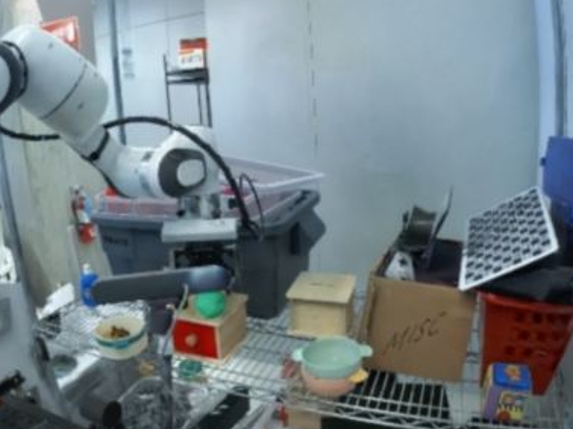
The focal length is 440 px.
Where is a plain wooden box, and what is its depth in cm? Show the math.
Position in the image: (316, 293)
Opposite edges: (289, 303), (353, 306)
Span in pixels = √((353 - 289)² + (306 - 303)²) = 64 px
Physical span ≈ 15.5 cm
Distance = focal length · physical span / span in pixels = 440 · 15.5 / 64 = 106.6 cm
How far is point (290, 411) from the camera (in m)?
1.268
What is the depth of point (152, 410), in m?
1.510
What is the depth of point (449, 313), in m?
0.772
